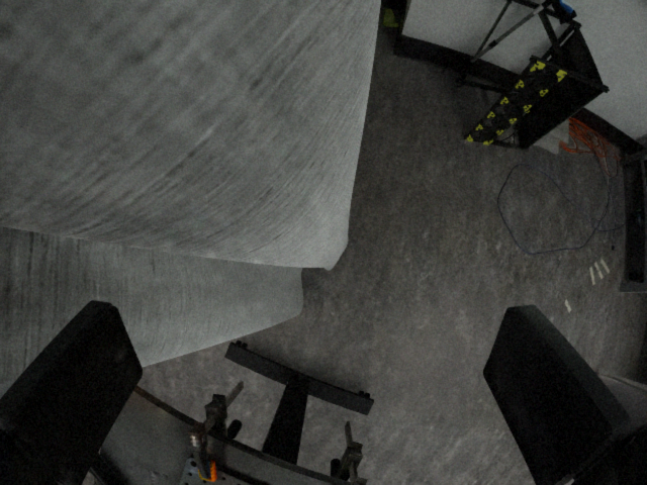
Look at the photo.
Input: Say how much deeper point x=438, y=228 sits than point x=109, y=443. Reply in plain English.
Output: My estimate is 0.90 meters.
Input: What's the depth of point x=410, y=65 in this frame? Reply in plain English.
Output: Its depth is about 1.37 meters.
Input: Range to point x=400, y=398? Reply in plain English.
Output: The camera is 1.20 meters from point x=400, y=398.
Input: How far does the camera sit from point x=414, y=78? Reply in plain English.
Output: It's about 1.36 meters away.
